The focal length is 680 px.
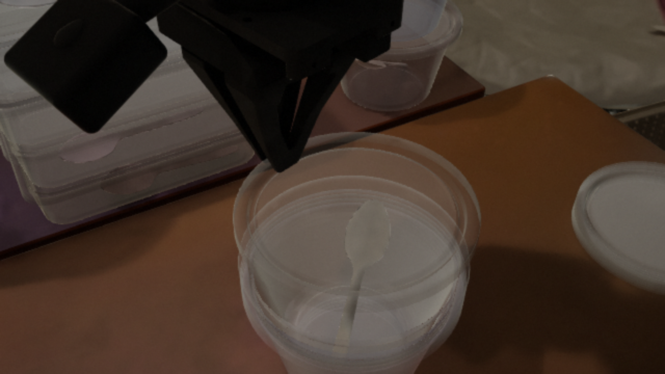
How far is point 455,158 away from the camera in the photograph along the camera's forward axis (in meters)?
0.54

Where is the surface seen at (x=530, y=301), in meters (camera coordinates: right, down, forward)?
(0.126, 0.073, 0.433)

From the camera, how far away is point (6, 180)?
0.52 meters

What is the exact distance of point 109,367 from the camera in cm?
39.7

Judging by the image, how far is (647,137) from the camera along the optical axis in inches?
28.65

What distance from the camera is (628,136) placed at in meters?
0.56

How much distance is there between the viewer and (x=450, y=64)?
2.095 ft

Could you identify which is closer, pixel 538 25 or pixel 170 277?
pixel 170 277

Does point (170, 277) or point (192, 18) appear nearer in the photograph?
point (192, 18)

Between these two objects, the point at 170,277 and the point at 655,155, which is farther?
the point at 655,155

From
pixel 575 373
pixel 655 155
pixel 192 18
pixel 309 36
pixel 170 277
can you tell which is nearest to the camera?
pixel 309 36

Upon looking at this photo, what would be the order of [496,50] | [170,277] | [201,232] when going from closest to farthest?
[170,277] → [201,232] → [496,50]

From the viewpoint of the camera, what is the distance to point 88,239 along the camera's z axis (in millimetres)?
472

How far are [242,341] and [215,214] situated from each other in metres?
0.11

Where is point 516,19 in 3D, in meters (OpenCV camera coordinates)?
(0.320, -0.291, 1.177)

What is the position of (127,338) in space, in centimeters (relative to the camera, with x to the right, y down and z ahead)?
(-12.4, 9.2, 41.2)

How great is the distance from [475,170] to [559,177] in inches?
2.52

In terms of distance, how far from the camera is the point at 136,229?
1.574 feet

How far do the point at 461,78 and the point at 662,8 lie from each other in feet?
2.37

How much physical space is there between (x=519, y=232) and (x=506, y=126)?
0.12m

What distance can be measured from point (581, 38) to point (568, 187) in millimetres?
697

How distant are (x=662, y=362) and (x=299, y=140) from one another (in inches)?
9.95

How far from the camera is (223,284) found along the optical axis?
44.3 centimetres
